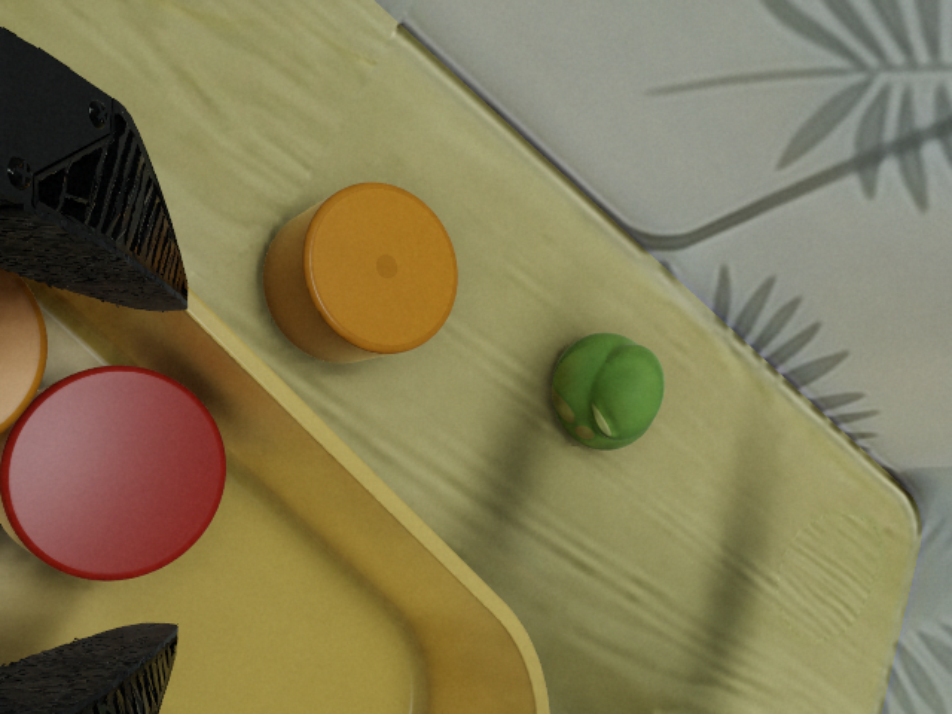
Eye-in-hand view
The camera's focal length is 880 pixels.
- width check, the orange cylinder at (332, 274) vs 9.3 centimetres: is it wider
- no
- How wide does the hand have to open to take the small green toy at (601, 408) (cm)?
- 4.3 centimetres
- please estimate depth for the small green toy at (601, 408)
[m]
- 0.329 metres
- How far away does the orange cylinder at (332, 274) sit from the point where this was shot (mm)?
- 262 millimetres
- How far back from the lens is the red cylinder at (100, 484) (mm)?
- 218 millimetres
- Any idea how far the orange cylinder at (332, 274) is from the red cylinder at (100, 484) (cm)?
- 8.7 centimetres
